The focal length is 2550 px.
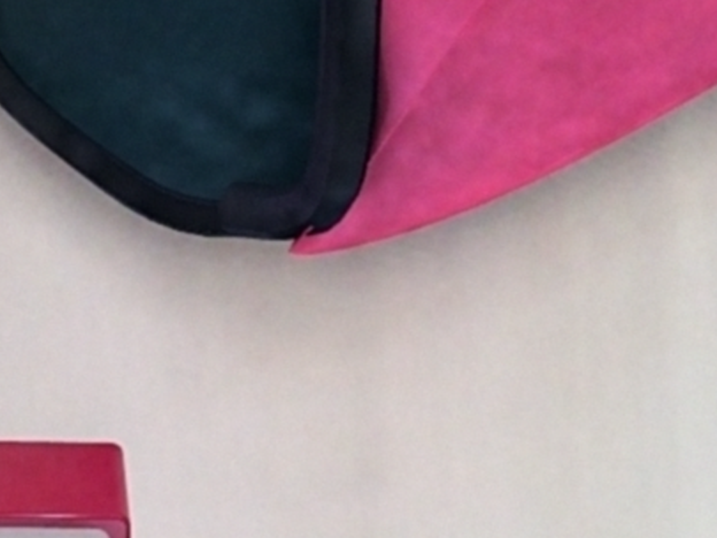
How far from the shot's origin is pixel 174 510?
31.6 centimetres

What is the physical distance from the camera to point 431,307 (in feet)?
1.035

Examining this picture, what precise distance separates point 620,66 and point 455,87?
0.062 feet

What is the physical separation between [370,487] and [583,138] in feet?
0.174

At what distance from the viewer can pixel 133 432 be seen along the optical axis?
1.031 ft

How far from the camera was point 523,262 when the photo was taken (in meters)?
0.316

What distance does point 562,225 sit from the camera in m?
0.315

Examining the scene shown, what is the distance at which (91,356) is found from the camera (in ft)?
1.024

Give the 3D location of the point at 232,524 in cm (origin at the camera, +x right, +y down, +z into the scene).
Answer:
(-1.6, 3.2, 31.7)

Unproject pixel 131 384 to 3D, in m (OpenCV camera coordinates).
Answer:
(-0.028, 0.014, 0.313)

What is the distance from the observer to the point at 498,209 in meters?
0.314

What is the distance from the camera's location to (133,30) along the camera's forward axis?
0.300m

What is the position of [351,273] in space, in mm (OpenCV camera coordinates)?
(-1, 1, 314)

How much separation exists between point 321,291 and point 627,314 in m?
0.038

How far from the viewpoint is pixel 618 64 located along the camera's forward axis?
292 millimetres
